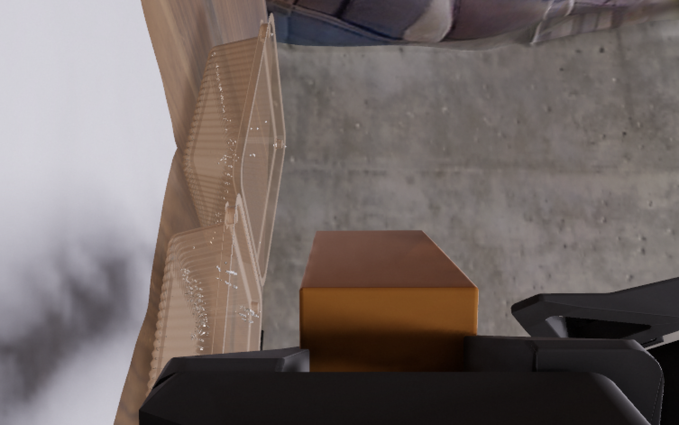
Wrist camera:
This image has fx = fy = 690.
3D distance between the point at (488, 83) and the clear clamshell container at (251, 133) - 54.3 centimetres
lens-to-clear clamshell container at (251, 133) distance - 54.4 centimetres
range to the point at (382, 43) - 93.8 centimetres
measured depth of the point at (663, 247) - 89.6 centimetres
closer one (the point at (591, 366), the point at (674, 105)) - The point at (591, 366)
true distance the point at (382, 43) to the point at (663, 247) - 45.7 centimetres
